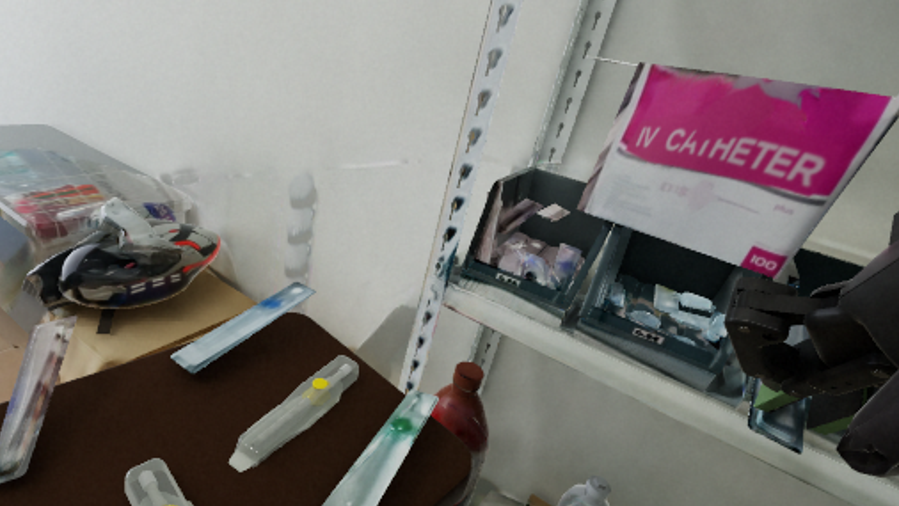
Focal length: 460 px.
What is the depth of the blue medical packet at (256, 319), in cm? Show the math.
Physical size ≈ 13.2 cm
Opposite edges: (180, 365), (310, 287)
Size in the image = √((310 − 180)² + (365 − 287)²) = 152 px
Distance = focal length × physical size ÷ size in the image = 460 × 13.2 ÷ 152 = 39.9 cm
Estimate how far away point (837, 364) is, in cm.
20.9
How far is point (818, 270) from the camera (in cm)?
49.1
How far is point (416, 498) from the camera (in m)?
0.298
